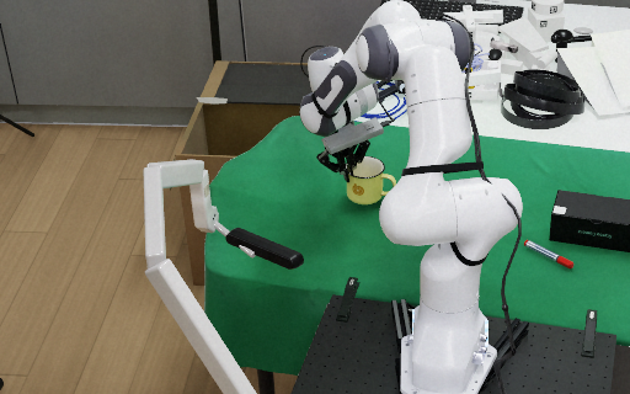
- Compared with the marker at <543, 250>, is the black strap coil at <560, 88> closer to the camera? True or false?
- false
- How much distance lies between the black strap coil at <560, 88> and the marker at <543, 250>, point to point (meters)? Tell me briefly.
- ~0.74 metres
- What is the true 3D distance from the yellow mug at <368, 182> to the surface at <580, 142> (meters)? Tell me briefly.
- Approximately 0.64 metres.
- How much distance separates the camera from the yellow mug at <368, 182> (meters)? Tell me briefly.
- Its depth is about 2.88 metres.
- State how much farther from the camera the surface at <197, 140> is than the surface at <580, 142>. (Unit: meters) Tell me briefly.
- Depth difference is 0.68 metres.
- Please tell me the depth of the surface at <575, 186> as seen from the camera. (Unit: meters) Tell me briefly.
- 2.97 metres.
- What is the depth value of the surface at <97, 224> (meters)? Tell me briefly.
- It's 4.19 metres away.
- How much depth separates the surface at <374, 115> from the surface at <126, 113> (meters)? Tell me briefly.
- Just about 1.39 metres.
